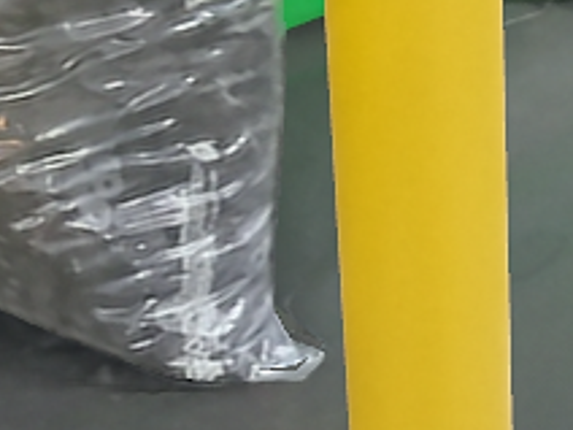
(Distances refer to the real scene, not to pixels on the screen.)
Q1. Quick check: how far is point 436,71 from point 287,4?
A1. 627 millimetres

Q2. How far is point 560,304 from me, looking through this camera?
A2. 541 millimetres

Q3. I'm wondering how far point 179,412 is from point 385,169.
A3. 437 millimetres

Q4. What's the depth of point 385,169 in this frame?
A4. 81 millimetres

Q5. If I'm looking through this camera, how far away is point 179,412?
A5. 511 millimetres

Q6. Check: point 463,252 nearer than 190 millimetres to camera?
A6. yes

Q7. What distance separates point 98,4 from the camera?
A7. 492 millimetres

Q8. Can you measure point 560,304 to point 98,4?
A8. 199 millimetres

